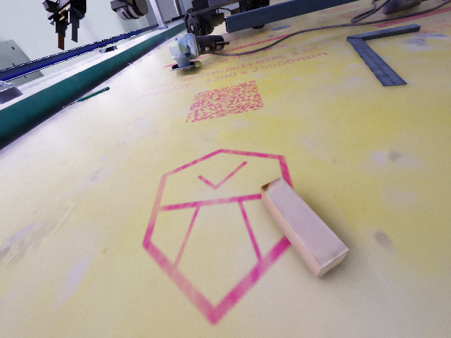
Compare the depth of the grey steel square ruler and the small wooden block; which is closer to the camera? small wooden block
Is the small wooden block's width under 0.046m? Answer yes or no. yes
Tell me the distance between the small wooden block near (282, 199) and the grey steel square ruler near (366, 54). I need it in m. 0.411
